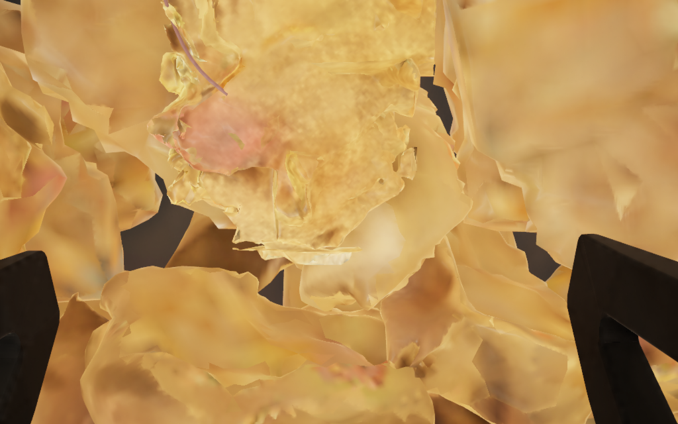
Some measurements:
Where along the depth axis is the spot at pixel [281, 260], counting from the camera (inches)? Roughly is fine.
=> 11 inches
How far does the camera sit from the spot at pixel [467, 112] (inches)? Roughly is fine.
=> 8 inches
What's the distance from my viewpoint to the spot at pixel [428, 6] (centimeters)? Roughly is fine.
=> 18 centimeters
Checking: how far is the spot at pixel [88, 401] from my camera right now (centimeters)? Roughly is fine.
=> 21 centimeters
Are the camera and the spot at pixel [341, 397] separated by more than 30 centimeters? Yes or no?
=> No
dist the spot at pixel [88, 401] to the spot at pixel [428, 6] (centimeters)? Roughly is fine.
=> 15 centimeters
